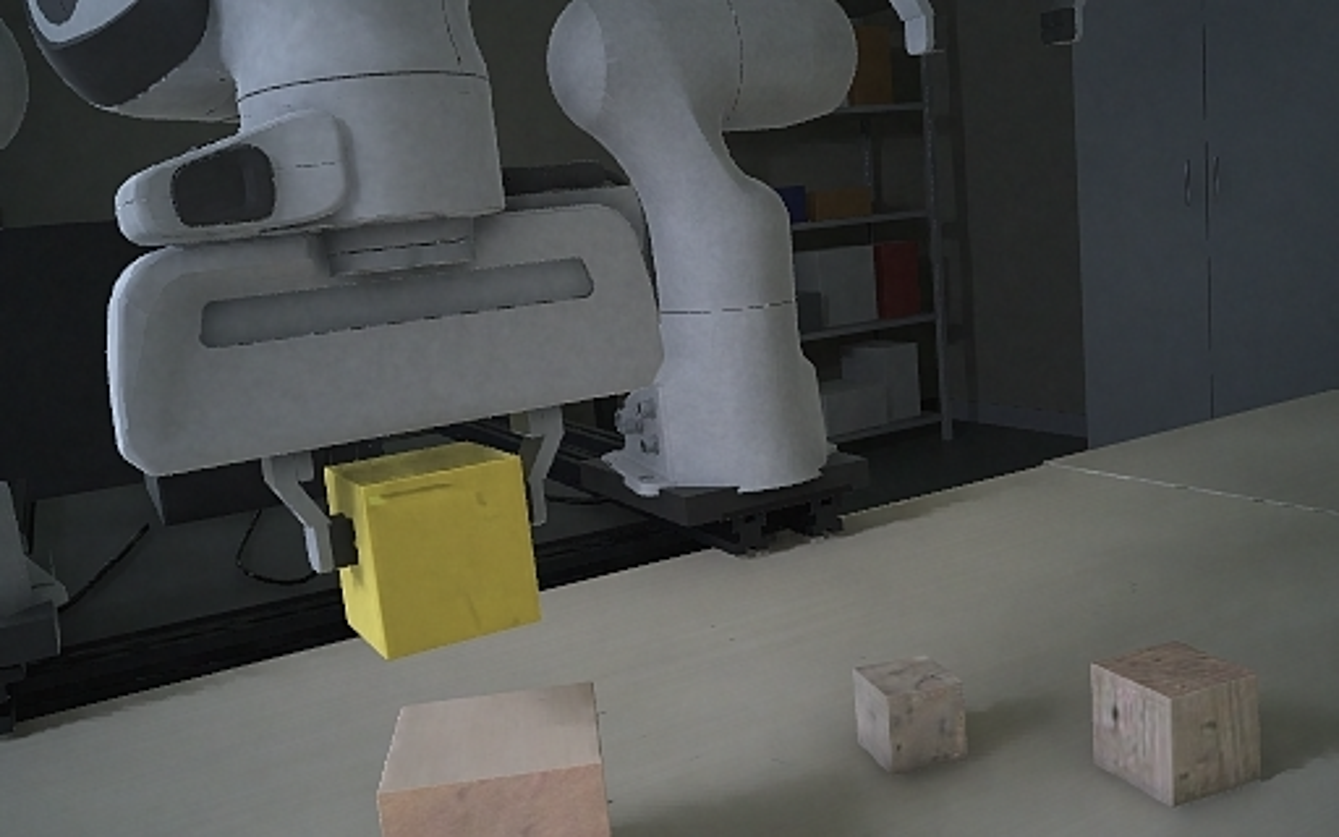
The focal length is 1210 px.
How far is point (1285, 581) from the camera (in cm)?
78.3
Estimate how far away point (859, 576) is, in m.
0.879
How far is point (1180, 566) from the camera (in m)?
0.834
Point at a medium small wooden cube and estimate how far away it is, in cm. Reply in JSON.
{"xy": [1180, 751], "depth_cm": 51.6}
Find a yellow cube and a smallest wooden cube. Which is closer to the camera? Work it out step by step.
Yellow cube: pixel (461, 545), depth ≈ 43.6 cm
Smallest wooden cube: pixel (921, 720), depth ≈ 57.2 cm
Depths: 43.6 < 57.2
Closer: yellow cube
